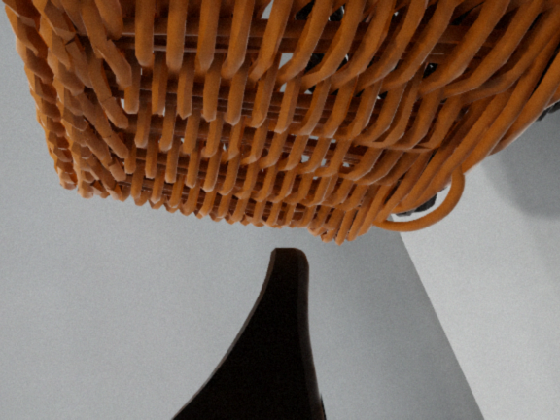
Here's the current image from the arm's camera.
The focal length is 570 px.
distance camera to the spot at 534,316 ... 269 millimetres
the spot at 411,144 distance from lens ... 123 millimetres
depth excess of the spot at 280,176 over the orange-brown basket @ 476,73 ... 56 millimetres
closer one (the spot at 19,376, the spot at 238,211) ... the spot at 238,211
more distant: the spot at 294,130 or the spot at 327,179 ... the spot at 327,179
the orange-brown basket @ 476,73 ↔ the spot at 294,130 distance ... 41 millimetres
